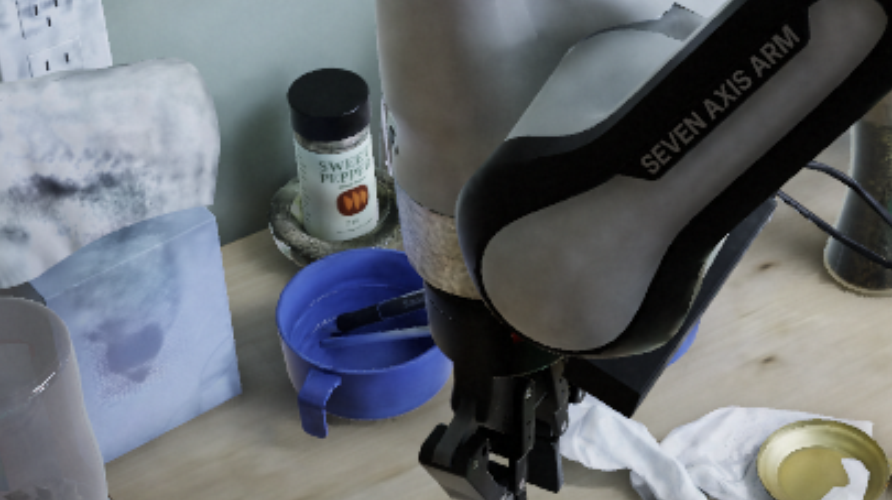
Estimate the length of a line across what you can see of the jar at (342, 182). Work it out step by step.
Real span ≈ 4.6 cm
Endpoints: (299, 187), (374, 179)
Apparent span = √((374 − 299)² + (187 − 179)²) = 75 px
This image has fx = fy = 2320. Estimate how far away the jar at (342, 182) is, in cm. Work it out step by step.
Distance = focal length × real span / apparent span = 2320 × 4.6 / 75 = 142.3 cm
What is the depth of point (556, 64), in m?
0.95
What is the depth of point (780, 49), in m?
0.79
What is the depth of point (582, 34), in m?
0.94
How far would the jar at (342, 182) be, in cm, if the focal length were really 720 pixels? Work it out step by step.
Distance = focal length × real span / apparent span = 720 × 4.6 / 75 = 44.2 cm
